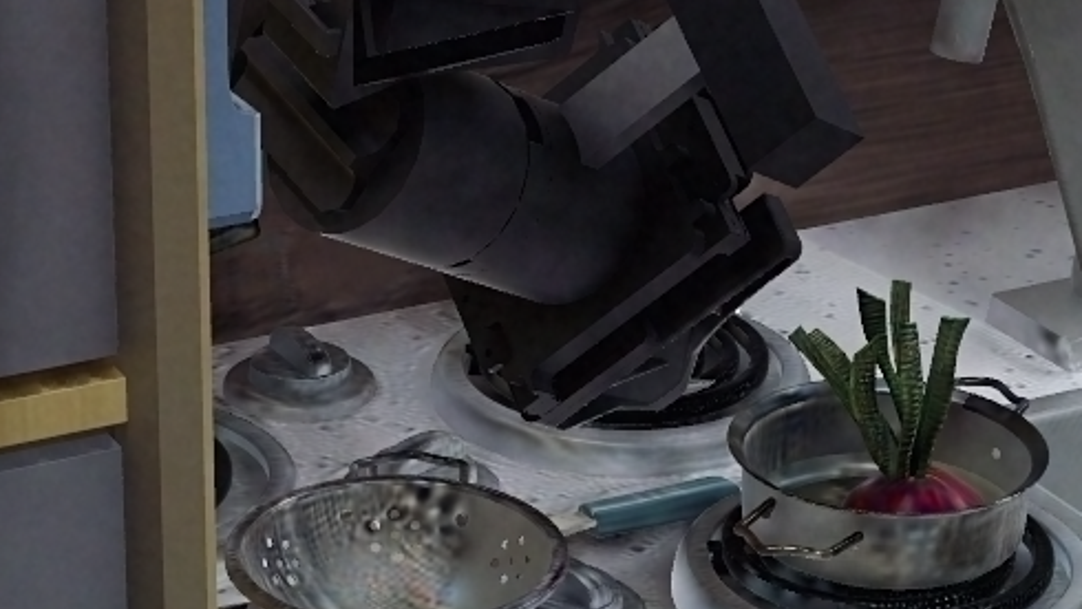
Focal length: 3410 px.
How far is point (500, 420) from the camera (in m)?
1.168
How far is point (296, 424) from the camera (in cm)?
119.1
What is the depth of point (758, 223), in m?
0.997
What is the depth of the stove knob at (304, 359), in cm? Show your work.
Actual size ≈ 3.5 cm
Endpoints: (251, 359), (351, 359)
Apparent size = 351 − 251 = 100 px
Distance from the camera = focal length × actual size / apparent size = 3410 × 3.5 / 100 = 119.3 cm
